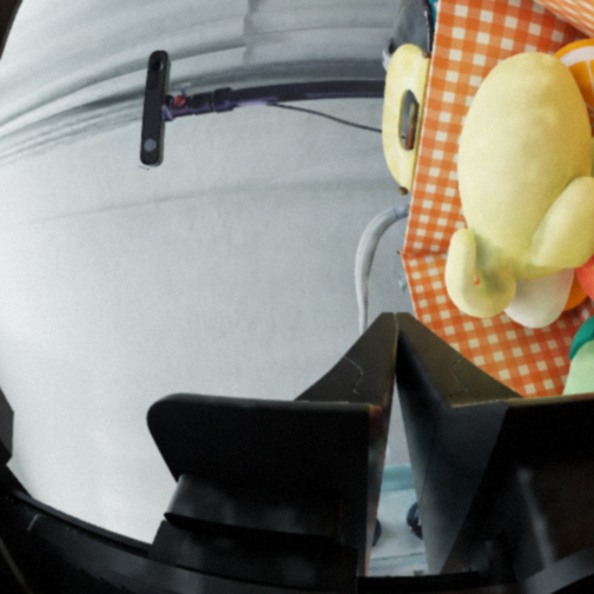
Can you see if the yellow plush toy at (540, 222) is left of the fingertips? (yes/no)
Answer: No
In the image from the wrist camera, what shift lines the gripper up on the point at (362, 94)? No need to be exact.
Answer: About 2 centimetres left and 11 centimetres up.
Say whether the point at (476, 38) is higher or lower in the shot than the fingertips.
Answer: The point at (476, 38) is higher in the shot.
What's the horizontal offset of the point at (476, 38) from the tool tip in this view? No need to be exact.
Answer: Estimate: 4 centimetres right.
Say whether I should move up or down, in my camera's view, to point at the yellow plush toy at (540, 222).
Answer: It's up.
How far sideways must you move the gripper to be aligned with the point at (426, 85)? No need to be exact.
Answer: That's 2 centimetres right.
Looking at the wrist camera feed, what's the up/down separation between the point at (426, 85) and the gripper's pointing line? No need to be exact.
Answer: 8 centimetres up.
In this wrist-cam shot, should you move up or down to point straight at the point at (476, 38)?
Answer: In the picture, up.
